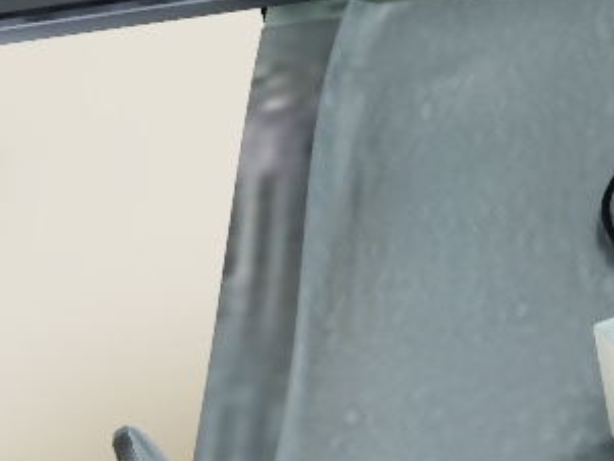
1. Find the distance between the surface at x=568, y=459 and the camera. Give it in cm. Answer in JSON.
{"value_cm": 95.5}
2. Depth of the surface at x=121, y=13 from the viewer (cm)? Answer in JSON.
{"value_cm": 126.4}
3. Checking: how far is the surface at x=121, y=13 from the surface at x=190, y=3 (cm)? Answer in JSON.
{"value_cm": 2.6}
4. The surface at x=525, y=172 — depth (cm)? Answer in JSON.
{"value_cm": 110.8}
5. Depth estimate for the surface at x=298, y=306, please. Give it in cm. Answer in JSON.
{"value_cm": 105.5}
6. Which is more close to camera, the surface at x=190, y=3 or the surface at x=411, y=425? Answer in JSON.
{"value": "surface at x=411, y=425"}
